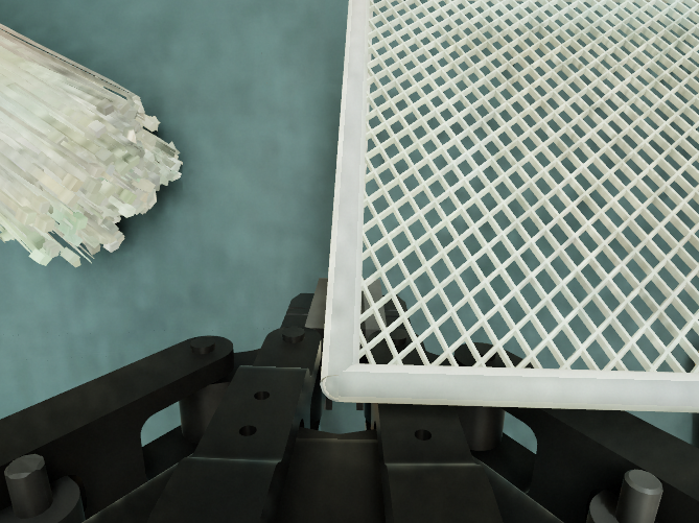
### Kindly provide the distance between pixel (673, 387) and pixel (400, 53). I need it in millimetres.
Around 212 millimetres

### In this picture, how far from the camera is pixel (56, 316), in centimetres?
Around 24.6 centimetres

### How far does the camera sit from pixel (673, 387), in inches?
Around 2.8 inches

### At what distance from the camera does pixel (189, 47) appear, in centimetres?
Around 25.4 centimetres

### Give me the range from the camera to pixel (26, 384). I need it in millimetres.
Around 244 millimetres

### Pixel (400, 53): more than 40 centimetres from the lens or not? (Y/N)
N

